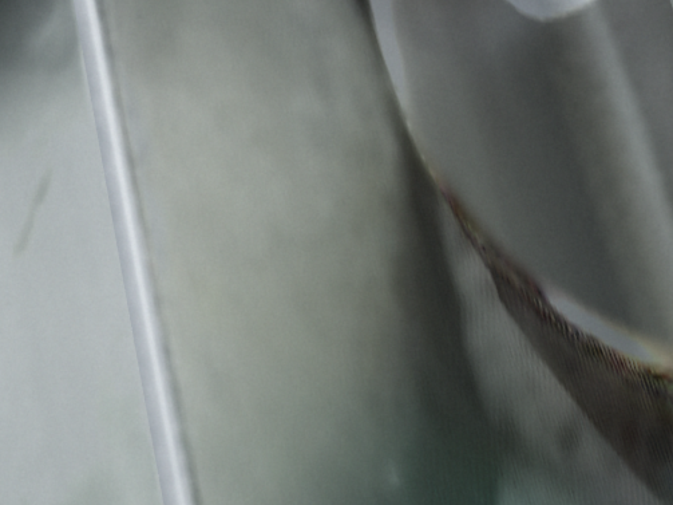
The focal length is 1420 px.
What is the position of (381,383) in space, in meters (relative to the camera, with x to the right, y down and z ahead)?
(0.012, 0.034, 0.367)

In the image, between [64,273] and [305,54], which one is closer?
[64,273]

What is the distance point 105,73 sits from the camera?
0.324m

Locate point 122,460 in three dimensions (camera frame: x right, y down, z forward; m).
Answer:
(-0.045, 0.043, 0.295)

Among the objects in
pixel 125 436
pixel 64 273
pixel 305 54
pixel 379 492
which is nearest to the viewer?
pixel 125 436

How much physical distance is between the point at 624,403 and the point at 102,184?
25.1 cm

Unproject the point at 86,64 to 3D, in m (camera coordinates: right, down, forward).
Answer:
(-0.057, -0.043, 0.326)

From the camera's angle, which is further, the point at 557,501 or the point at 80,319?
the point at 557,501

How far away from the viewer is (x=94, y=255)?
312 mm

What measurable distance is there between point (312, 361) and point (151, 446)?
0.207 feet

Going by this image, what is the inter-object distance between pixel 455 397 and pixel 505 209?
0.106 meters

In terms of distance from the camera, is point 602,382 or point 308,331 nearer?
point 308,331

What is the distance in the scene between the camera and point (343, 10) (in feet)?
1.452

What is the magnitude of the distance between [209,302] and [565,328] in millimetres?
199

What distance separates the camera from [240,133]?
14.17 inches

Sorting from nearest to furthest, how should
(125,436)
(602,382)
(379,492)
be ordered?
(125,436) < (379,492) < (602,382)

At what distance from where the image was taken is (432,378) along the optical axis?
391mm

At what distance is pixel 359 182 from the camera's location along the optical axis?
0.403m

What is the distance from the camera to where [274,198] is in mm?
361

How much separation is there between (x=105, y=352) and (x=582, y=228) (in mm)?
279

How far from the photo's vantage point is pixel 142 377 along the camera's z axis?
297 mm

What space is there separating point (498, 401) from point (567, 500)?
4.0cm

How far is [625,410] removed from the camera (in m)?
0.500
